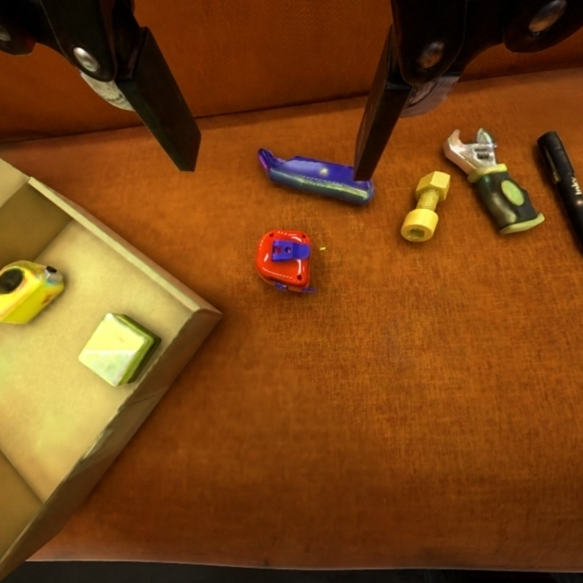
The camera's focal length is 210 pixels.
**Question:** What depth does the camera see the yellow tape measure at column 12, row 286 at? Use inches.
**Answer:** Roughly 7.9 inches.

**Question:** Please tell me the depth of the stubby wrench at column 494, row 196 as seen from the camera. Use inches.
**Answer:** Roughly 8.6 inches.

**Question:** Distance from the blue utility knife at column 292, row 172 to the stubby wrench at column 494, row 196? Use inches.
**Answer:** Roughly 8.1 inches.

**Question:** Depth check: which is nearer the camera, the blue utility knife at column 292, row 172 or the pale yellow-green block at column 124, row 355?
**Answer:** The pale yellow-green block.

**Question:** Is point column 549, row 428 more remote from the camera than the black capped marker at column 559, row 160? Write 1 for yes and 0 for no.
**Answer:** 0

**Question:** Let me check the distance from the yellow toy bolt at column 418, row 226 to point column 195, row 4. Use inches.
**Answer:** Roughly 12.1 inches.

